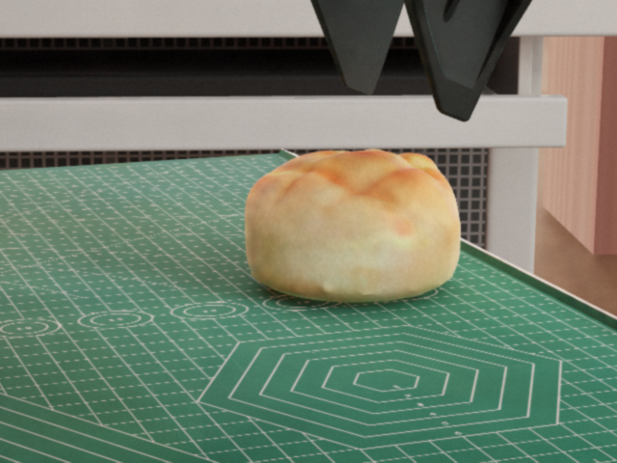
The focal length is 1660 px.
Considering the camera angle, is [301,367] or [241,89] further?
[241,89]

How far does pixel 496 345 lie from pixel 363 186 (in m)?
0.08

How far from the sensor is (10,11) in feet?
4.25

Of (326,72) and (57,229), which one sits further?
(326,72)

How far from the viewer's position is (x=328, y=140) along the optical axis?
134.7 cm

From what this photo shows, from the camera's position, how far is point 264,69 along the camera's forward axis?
4.549 feet

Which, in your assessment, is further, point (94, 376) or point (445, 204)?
point (445, 204)

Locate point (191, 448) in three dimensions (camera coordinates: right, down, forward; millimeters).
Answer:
(-31, 57, 439)

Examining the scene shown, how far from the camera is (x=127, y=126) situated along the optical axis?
1330 millimetres

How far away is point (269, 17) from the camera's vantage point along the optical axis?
1315 mm

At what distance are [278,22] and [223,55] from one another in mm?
169

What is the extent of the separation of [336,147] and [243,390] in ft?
2.86

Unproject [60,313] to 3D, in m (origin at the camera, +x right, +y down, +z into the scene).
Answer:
(-0.084, 0.028, 0.563)

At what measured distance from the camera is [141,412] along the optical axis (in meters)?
0.47

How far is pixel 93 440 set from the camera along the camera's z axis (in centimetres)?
44.4

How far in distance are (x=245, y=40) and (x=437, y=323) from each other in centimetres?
108.6

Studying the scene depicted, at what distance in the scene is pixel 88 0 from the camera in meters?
1.30
